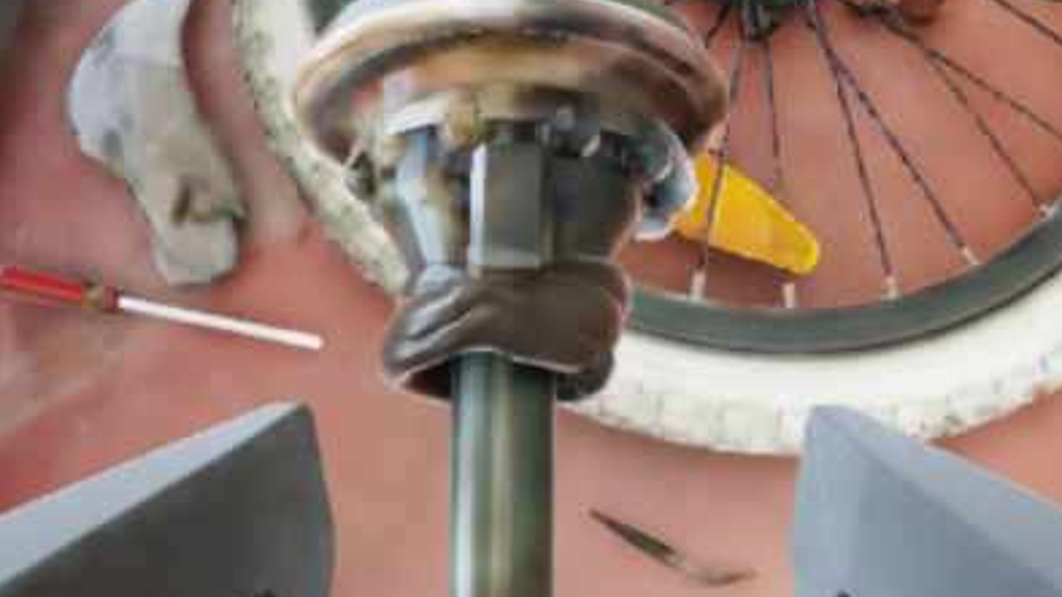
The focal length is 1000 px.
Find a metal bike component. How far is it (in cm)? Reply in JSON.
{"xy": [482, 536], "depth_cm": 8.1}
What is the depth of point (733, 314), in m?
0.30
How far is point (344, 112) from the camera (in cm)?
8.9
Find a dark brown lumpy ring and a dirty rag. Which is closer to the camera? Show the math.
Dark brown lumpy ring: pixel (579, 347), depth: about 8.2 cm
Dirty rag: pixel (128, 98), depth: about 32.1 cm
Compare the depths: 8.2 < 32.1
Answer: dark brown lumpy ring
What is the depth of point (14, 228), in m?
0.35
